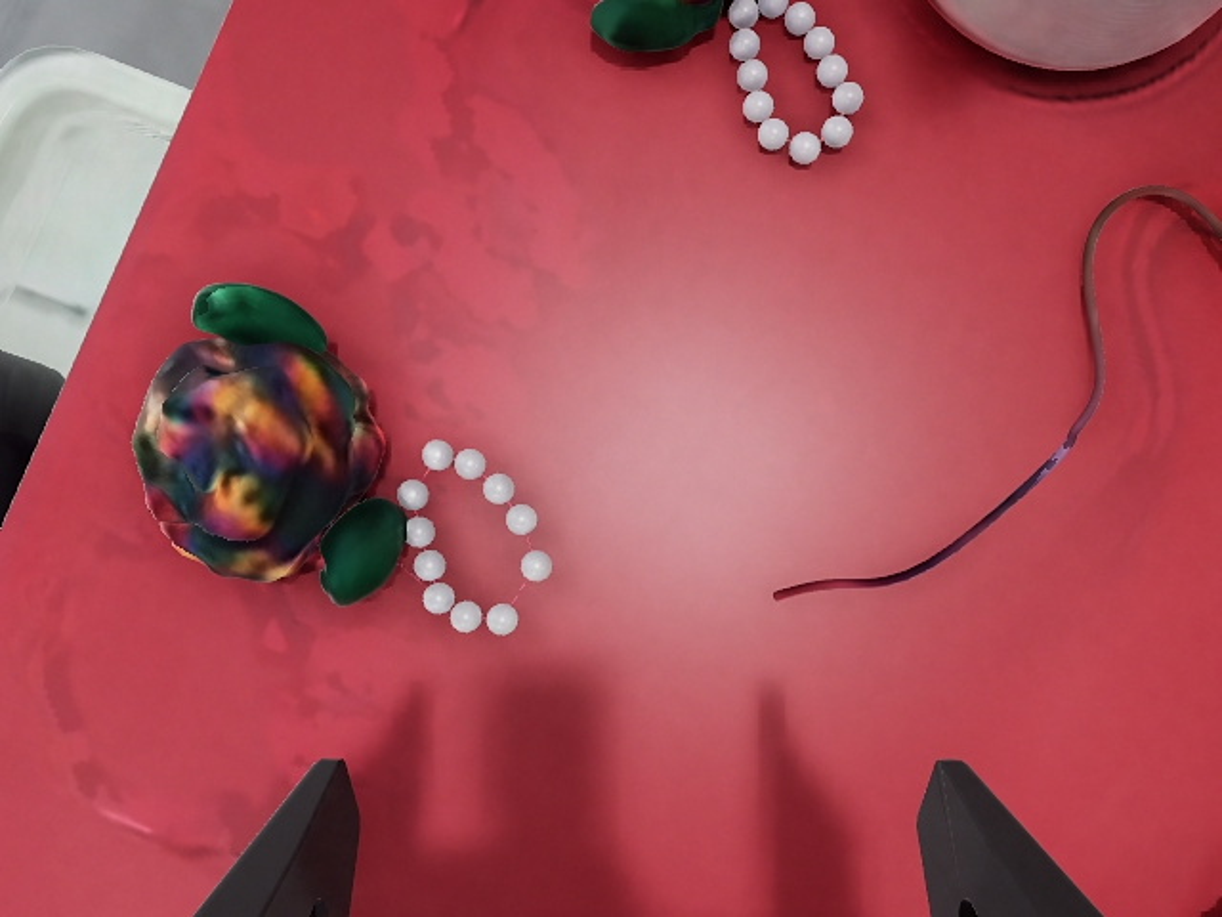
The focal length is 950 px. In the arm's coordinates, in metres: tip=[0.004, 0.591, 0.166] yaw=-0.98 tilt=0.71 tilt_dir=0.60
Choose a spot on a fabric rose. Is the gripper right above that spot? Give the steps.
Fabric rose: pixel (233, 497)
Going straight down, the gripper lands at: (630, 667)
Error right in the picture ≈ -0.077 m
Error up in the picture ≈ 0.037 m
Picture right, in the arm's axes = (cos(yaw), sin(yaw)) = (cos(-0.98), sin(-0.98)) = (0.557, -0.830)
Picture up, in the arm's axes = (-sin(yaw), cos(yaw)) = (0.830, 0.557)
Move = error right · picture right + error up · picture up = -0.077 · (0.557, -0.830) + 0.037 · (0.830, 0.557) = (-0.012, 0.085) m
Target = tip + move = (0.004, 0.591) + (-0.012, 0.085) = (-0.008, 0.676) m
Length of the move = √((-0.012)² + 0.085²) = 0.086 m
Lined up (within 0.02 m)? 0.086 ≥ 0.02, so no
